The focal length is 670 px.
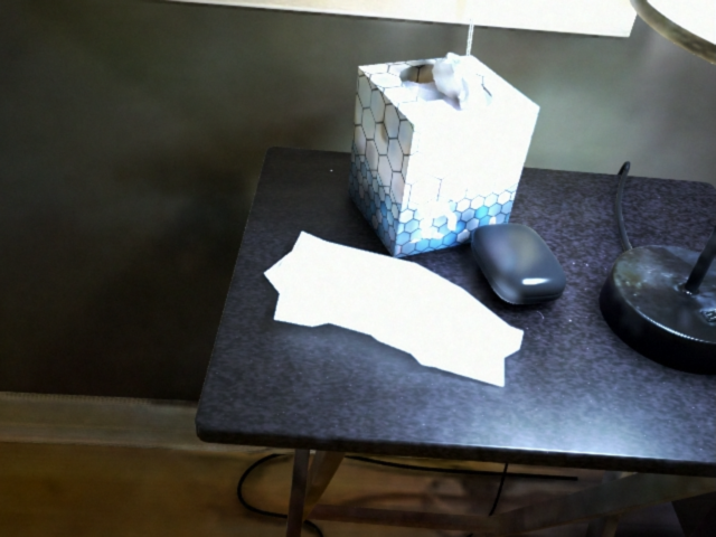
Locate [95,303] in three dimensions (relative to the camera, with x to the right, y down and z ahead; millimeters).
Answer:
(-388, 52, 986)

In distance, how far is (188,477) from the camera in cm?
113.6

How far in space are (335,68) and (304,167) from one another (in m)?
0.152

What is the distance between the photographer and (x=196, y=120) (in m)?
0.800

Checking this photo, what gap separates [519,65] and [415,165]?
0.321 meters

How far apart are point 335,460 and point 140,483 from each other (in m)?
0.687

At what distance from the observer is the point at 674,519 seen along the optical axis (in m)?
1.147

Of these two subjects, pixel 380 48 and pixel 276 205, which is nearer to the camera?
pixel 276 205

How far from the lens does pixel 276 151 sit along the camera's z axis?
69.8 cm

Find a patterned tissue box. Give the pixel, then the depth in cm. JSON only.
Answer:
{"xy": [417, 126], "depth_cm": 48.9}

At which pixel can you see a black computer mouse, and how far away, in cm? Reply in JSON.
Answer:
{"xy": [534, 275], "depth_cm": 52.0}

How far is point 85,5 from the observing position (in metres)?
0.714

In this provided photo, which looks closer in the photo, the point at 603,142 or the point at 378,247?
the point at 378,247

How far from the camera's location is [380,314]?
495 millimetres

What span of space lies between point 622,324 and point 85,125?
64.3 centimetres

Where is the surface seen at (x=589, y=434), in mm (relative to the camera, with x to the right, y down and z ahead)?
(154, 110, 443)

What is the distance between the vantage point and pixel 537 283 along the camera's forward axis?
517 mm

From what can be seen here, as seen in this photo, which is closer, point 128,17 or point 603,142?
point 128,17

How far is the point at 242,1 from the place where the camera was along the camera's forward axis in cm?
69.8
